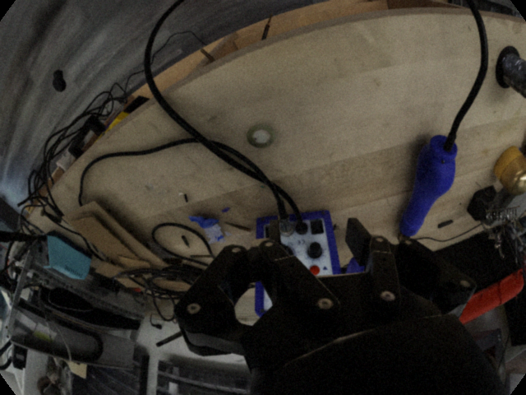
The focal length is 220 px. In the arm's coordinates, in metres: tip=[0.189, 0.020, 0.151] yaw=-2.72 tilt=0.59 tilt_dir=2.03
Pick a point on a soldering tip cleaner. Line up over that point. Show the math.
Soldering tip cleaner: pixel (504, 166)
Where the gripper would land: (301, 159)
Offset right in the image ≈ 0.330 m
Offset up in the image ≈ 0.022 m (measured parallel to the ground, though from here the point appears below the landing spot)
Image right, in the arm's axes = (cos(yaw), sin(yaw)) = (cos(-2.72), sin(-2.72)) = (-0.912, -0.409)
Image up, in the arm's axes = (-sin(yaw), cos(yaw)) = (0.409, -0.912)
Move = offset right × image right + offset up × image up = 0.330 × (-0.912, -0.409) + 0.022 × (0.409, -0.912) = (-0.292, -0.155) m
Goal = tip + move = (0.189, 0.020) + (-0.292, -0.155) = (-0.103, -0.135) m
Distance to move = √((-0.292)² + (-0.155)²) = 0.331 m
Lined up to begin with (within 0.02 m)? 0.331 ≥ 0.02, so no
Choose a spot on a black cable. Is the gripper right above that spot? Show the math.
Black cable: pixel (191, 230)
Where the gripper would land: (301, 159)
Offset right in the image ≈ -0.159 m
Offset up in the image ≈ -0.132 m
Image right, in the arm's axes = (cos(yaw), sin(yaw)) = (cos(-2.72), sin(-2.72)) = (-0.912, -0.409)
Image up, in the arm's axes = (-sin(yaw), cos(yaw)) = (0.409, -0.912)
Move = offset right × image right + offset up × image up = -0.159 × (-0.912, -0.409) + (-0.132) × (0.409, -0.912) = (0.091, 0.185) m
Goal = tip + move = (0.189, 0.020) + (0.091, 0.185) = (0.280, 0.205) m
Distance to move = √(0.091² + 0.185²) = 0.206 m
Lined up (within 0.02 m)? 0.206 ≥ 0.02, so no
